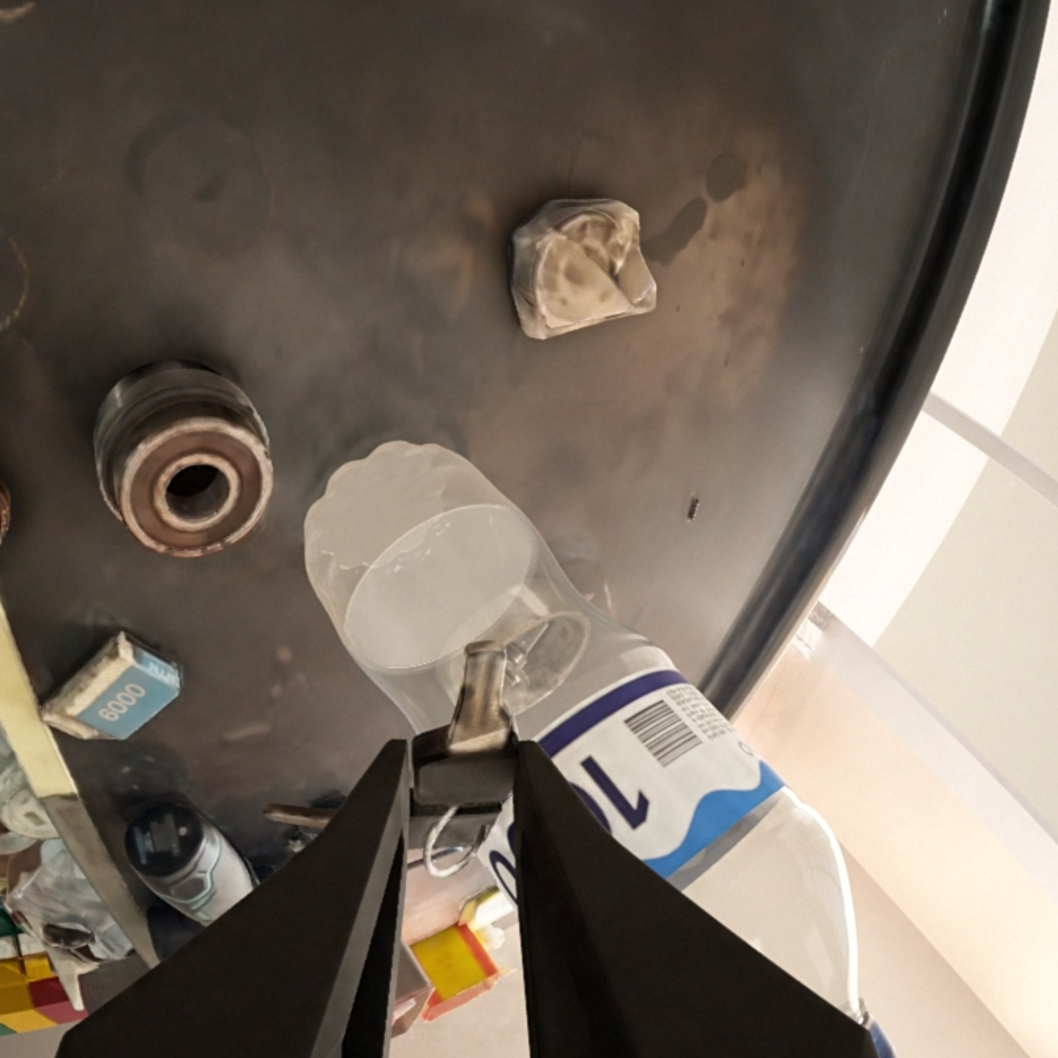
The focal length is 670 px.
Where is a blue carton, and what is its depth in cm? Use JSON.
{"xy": [83, 700], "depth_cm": 23.1}
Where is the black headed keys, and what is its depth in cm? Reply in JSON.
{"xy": [473, 750], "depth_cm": 10.0}
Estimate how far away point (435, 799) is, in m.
0.111
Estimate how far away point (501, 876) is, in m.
0.157
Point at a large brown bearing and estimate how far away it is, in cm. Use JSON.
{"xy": [248, 496], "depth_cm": 18.9}
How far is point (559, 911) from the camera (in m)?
0.065
